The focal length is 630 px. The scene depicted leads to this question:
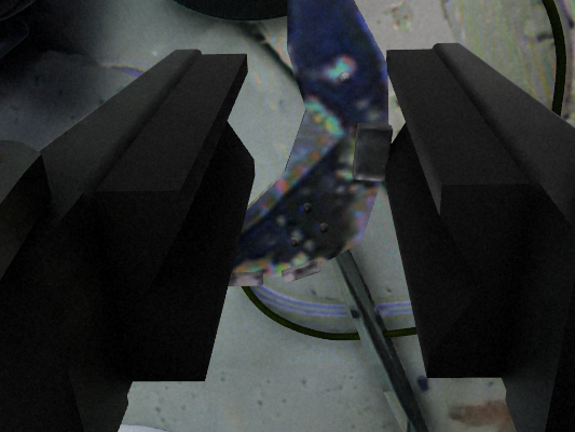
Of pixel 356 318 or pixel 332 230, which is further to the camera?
pixel 356 318

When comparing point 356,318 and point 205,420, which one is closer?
point 356,318

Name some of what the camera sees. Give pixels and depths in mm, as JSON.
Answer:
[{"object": "grey metal tweezers", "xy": [393, 381], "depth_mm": 230}, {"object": "blue curved band", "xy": [306, 232], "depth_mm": 115}]

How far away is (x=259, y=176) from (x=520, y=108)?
6.52 inches

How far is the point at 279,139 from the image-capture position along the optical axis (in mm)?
223

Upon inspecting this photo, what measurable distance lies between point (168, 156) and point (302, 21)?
0.046 meters

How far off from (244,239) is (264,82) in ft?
0.372

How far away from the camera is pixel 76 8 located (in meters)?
0.230

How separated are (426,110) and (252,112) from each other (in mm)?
155

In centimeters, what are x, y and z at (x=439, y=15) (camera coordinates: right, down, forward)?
(4.8, -6.3, 19.4)

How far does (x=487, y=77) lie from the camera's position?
0.265 ft

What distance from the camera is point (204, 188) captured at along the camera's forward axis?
3.33 inches

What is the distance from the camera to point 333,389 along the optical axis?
0.824ft

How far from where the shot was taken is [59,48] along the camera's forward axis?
0.237 metres

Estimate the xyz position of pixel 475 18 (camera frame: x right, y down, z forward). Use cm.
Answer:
(5.8, -6.1, 19.1)

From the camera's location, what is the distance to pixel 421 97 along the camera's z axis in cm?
7.7

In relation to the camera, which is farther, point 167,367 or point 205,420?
point 205,420

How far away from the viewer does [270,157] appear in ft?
0.743
